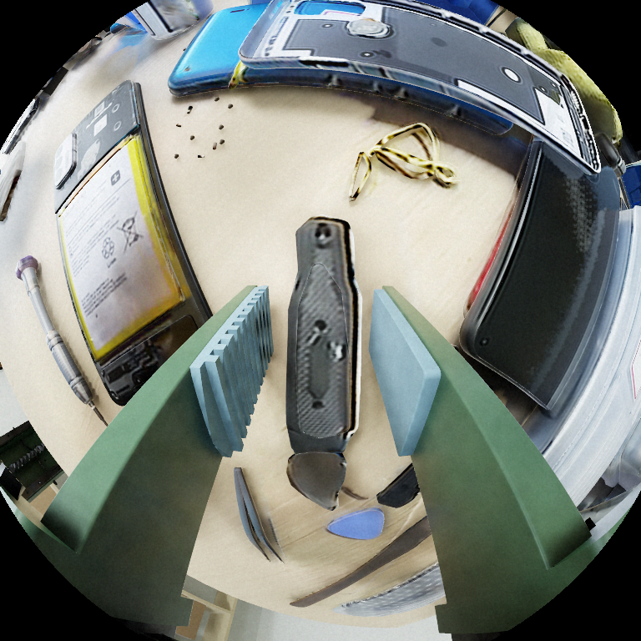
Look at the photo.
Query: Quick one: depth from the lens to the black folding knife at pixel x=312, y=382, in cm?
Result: ~8.1 centimetres
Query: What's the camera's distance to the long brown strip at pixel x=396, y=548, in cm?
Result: ~10.6 centimetres
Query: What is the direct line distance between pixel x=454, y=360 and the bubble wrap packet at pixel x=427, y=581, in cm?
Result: ~22.2 centimetres
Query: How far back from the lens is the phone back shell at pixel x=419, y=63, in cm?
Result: ~5.5 centimetres
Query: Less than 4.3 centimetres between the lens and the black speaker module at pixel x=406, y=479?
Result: no
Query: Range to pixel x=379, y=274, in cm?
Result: ~8.3 centimetres
